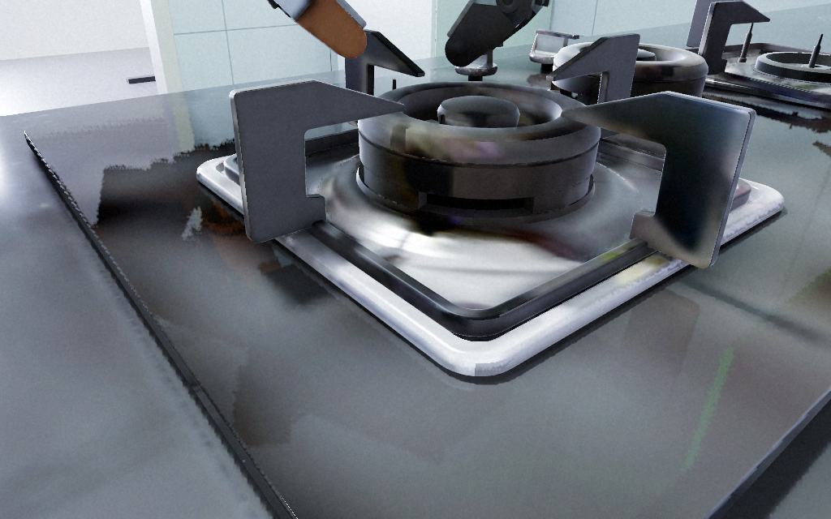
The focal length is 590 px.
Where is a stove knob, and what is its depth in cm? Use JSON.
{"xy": [553, 40], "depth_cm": 52.0}
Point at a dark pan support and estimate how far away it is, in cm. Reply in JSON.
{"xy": [699, 126], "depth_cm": 18.6}
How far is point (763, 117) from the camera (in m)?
0.404
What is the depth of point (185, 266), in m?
0.213
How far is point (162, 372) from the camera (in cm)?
17.7
